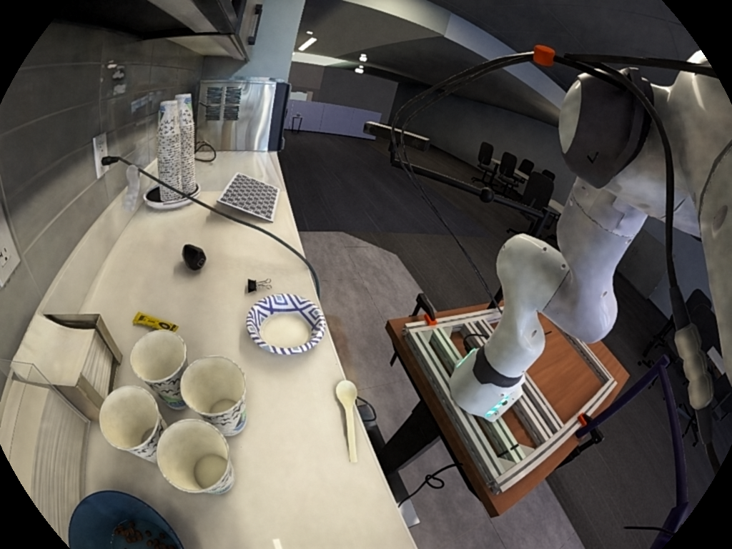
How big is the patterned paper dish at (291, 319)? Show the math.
Physical span ~ 14.8 cm
Opposite edges: (246, 324), (325, 324)
Span in pixels = 325 - 246 = 79 px
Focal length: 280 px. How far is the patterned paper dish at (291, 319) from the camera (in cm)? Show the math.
Depth = focal length * physical span / span in pixels = 280 * 14.8 / 79 = 52.5 cm
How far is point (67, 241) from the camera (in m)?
0.354
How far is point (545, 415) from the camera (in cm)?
57.3
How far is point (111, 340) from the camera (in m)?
0.328
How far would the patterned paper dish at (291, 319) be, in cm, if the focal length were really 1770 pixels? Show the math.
Depth = focal length * physical span / span in pixels = 1770 * 14.8 / 79 = 331.6 cm
